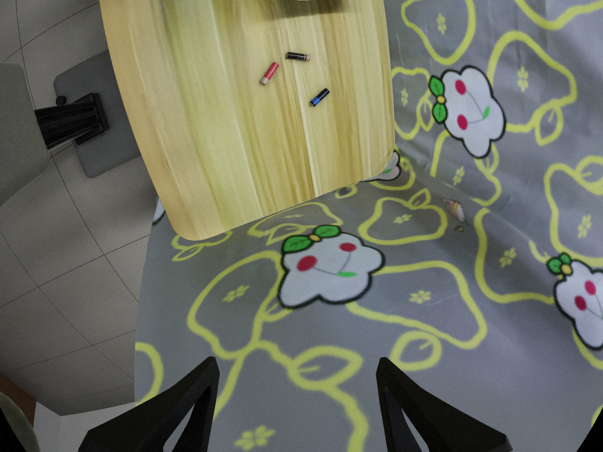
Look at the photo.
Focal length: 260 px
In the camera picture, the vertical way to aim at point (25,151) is up.
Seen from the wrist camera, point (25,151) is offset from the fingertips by 316 mm to the left.
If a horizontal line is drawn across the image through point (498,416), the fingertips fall above it.
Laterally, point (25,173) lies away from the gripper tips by 308 mm to the left.
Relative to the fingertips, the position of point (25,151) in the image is higher.
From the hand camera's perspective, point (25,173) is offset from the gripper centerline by 103 mm up.
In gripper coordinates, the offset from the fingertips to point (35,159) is 319 mm to the left, 116 mm up and 121 mm forward.
